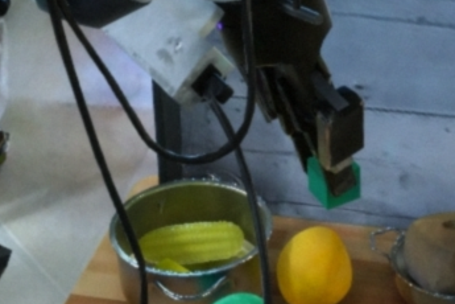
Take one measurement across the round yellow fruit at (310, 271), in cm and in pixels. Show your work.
Physical size ≈ 6.1 cm
Opposite edges: (279, 287), (348, 253)
Size in pixels = √((348 − 279)² + (287 − 253)²) = 77 px
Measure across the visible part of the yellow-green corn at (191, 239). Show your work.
Physical size ≈ 3.4 cm
Opposite edges: (189, 223), (194, 262)
Size in pixels = √((194 − 189)² + (262 − 223)²) = 39 px
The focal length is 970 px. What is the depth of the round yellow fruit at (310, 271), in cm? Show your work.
Distance from the camera = focal length × physical size / size in pixels = 970 × 6.1 / 77 = 76.8 cm
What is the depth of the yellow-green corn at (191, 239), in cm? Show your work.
Distance from the camera = focal length × physical size / size in pixels = 970 × 3.4 / 39 = 84.6 cm
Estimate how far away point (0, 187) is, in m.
2.018
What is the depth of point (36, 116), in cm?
228.8
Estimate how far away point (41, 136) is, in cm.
220.3
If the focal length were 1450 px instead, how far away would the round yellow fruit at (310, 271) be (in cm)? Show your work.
Distance from the camera = focal length × physical size / size in pixels = 1450 × 6.1 / 77 = 114.9 cm
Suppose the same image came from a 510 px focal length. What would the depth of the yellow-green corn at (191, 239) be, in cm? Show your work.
Distance from the camera = focal length × physical size / size in pixels = 510 × 3.4 / 39 = 44.5 cm
